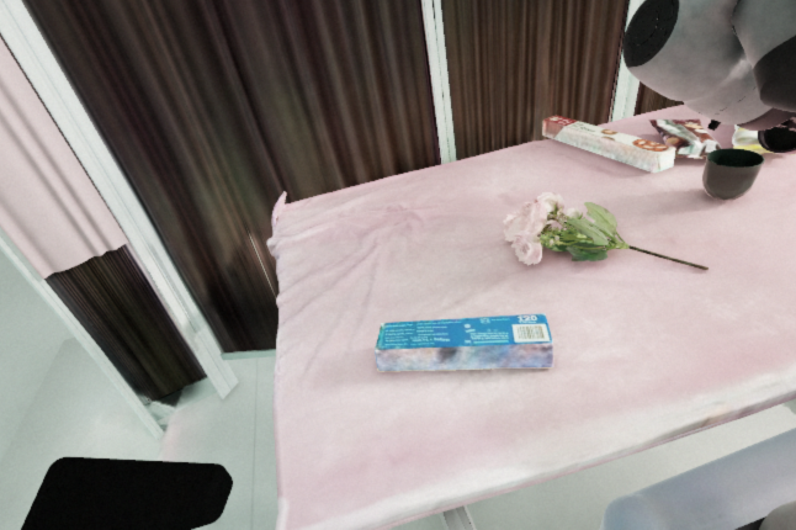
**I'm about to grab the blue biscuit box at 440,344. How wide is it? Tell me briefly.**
Best guess: 6.4 centimetres.

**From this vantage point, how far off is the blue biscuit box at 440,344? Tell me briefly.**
Roughly 51.9 centimetres from the viewpoint.

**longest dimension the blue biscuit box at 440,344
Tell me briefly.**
Approximately 21.1 centimetres.

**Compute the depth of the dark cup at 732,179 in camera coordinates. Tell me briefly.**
The dark cup at 732,179 sits about 69.6 centimetres away.

